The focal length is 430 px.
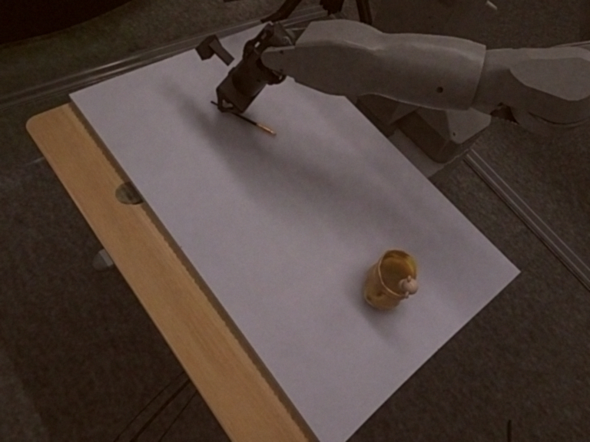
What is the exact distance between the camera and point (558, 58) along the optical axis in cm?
58.2

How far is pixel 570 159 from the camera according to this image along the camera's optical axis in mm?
1901

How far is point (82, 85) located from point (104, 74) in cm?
9.1

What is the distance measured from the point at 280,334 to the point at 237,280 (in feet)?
0.38

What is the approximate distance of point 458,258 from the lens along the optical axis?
826 mm

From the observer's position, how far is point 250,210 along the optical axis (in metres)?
0.80

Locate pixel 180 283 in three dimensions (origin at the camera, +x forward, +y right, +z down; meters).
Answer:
(0.727, -0.192, 0.105)

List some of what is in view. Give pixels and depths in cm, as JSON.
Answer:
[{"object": "yellow holder", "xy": [394, 278], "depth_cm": 77.7}]

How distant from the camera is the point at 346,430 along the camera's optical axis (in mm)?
644

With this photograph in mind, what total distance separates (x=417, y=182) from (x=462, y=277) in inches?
8.47

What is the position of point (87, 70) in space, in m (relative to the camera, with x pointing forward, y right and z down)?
(1.633, -0.783, -0.569)

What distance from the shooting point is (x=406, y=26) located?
3.413ft

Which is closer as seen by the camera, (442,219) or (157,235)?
(157,235)

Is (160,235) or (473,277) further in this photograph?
(473,277)

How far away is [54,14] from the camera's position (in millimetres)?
1543

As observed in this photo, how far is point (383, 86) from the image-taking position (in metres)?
0.66

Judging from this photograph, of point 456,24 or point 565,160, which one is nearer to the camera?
point 456,24

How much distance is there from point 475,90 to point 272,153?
39.4 cm
